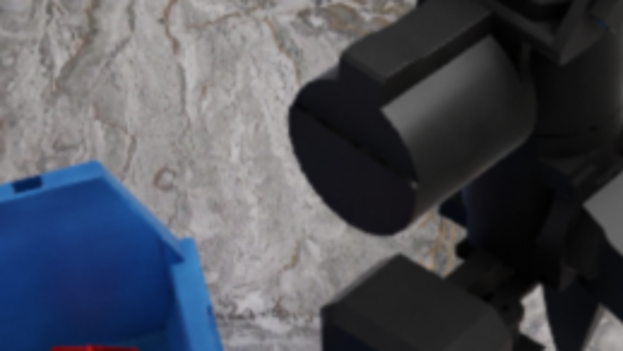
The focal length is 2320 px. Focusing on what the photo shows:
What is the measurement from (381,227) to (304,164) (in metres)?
0.035

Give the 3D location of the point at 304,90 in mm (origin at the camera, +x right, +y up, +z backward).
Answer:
(-2, 28, -752)

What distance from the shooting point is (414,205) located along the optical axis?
2.414ft

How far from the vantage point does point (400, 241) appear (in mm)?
1081

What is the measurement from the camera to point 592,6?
735 millimetres

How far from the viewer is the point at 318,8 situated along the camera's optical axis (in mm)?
1176

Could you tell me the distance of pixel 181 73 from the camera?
1.159 meters

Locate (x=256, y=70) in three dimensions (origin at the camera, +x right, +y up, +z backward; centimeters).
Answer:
(-2.8, 5.2, -115.5)

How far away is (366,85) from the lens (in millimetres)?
726

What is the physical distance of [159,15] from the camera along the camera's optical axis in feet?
3.887

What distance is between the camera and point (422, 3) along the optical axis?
29.54 inches

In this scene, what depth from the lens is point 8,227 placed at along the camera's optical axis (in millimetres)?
977

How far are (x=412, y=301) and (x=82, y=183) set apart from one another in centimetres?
20.2

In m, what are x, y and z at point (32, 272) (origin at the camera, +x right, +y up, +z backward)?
(-0.120, -0.042, -1.004)
